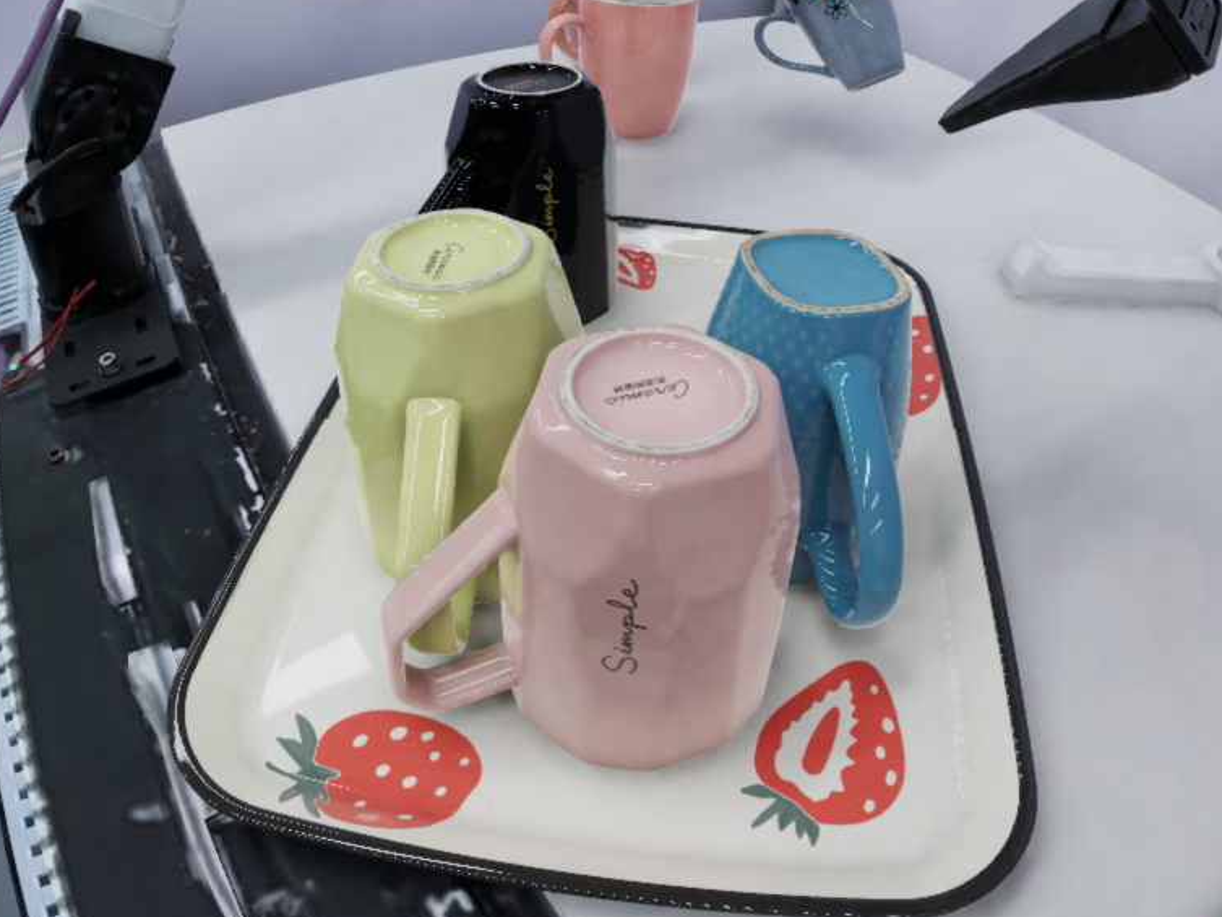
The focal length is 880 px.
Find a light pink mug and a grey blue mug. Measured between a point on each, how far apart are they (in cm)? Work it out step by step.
Light pink mug: at (599, 596), depth ≈ 19.8 cm
Grey blue mug: at (839, 17), depth ≈ 51.3 cm
Offset across the image ≈ 32.5 cm
Depth offset = 51.3 - 19.8 = 31.5 cm
Straight-line distance = √(offset across the image² + depth offset²) = √(32.5² + 31.5²) = 45.3 cm
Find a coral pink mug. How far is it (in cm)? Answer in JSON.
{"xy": [620, 36], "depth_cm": 53.7}
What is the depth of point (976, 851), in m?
0.219
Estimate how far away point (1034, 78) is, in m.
0.217
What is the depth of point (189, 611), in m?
0.278
